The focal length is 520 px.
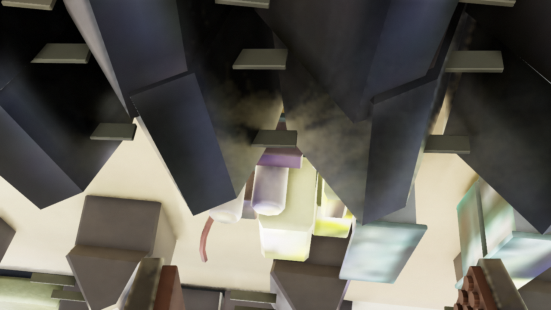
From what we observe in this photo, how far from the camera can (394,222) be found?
0.12 metres

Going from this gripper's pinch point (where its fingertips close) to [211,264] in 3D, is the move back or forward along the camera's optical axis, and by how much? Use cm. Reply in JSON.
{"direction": "forward", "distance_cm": 14.6}

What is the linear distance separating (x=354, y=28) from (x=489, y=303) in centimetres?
6.9

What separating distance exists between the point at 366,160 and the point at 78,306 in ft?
0.89

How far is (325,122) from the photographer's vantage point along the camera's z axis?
8.3 centimetres

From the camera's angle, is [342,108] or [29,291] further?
[29,291]

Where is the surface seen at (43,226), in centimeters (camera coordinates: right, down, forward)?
(-10.7, 3.3, 24.1)

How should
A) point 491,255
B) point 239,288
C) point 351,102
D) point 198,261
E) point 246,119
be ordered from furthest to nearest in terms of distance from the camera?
point 239,288
point 198,261
point 491,255
point 246,119
point 351,102

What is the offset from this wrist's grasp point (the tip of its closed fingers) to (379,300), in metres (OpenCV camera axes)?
(0.049, 0.054, 0.171)

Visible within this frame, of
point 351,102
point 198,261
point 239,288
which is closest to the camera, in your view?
point 351,102

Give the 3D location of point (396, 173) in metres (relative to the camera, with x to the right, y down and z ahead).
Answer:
(0.019, 0.003, 0.083)

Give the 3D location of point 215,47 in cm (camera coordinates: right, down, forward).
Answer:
(-0.8, -1.5, 7.2)

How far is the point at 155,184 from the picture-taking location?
0.19 m

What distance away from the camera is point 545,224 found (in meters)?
0.09

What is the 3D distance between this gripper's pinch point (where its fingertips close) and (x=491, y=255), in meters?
0.05

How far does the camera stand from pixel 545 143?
7.8 cm

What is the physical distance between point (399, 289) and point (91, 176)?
8.05 inches

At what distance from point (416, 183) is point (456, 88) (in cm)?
8.6

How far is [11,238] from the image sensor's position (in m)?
0.24

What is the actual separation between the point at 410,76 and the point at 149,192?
152mm

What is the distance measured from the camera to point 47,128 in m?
0.09

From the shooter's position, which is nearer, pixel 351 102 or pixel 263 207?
pixel 351 102

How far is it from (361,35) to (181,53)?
0.90 inches

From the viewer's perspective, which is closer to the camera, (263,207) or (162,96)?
(162,96)

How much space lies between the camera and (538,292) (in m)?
0.18

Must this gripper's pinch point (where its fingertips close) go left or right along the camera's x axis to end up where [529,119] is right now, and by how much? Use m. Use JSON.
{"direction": "right", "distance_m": 0.029}

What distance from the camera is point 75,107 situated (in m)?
0.10
